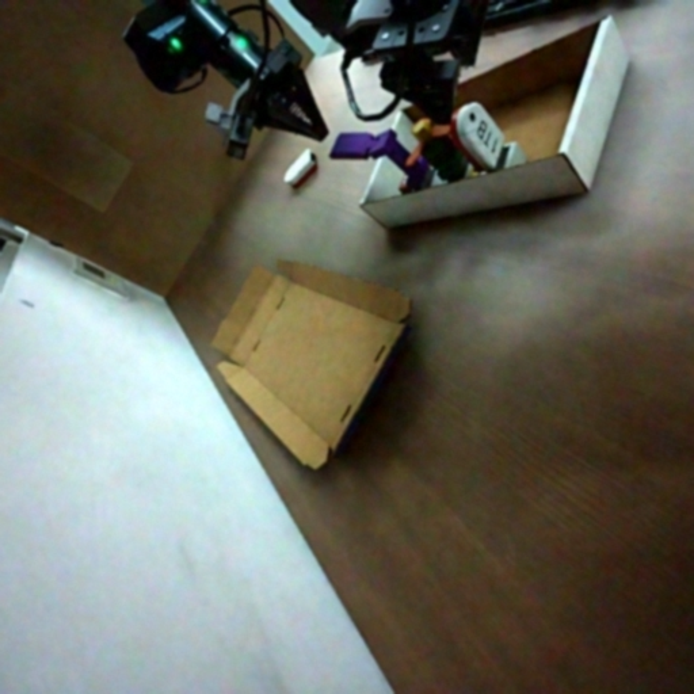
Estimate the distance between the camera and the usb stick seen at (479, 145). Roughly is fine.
about 51 centimeters
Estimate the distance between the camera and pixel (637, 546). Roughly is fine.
about 33 centimeters
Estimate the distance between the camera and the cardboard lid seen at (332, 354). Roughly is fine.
about 68 centimeters
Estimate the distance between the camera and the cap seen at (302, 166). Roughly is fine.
about 99 centimeters
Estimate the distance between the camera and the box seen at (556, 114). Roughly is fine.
about 56 centimeters
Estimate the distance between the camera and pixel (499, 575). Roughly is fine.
about 39 centimeters
